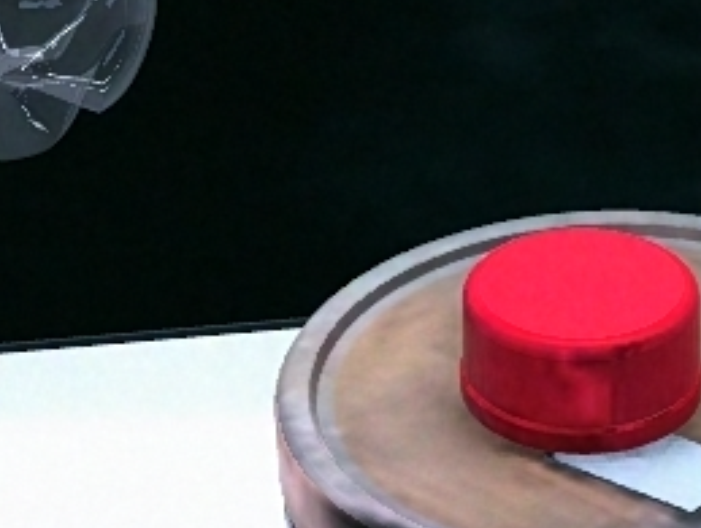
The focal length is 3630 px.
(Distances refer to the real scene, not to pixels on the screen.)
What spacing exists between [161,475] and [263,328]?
4.2 cm

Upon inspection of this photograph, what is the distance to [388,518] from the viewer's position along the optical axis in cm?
43.0

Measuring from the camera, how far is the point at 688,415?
445 mm

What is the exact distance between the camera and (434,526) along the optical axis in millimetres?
430

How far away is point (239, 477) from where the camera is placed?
0.540 metres

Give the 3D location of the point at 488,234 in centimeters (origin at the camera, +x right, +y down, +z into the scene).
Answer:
(1.8, -0.4, 48.4)

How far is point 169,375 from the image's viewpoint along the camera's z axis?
1.852 ft

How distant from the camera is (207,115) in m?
0.646

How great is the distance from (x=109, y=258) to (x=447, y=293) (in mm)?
141

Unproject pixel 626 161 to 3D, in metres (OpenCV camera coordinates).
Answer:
(0.047, -0.018, 0.626)

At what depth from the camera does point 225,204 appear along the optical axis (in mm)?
619

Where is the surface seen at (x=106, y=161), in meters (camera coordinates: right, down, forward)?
(-0.042, -0.018, 0.634)

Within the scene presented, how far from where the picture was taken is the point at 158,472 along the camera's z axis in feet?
1.778

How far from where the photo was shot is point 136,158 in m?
0.634
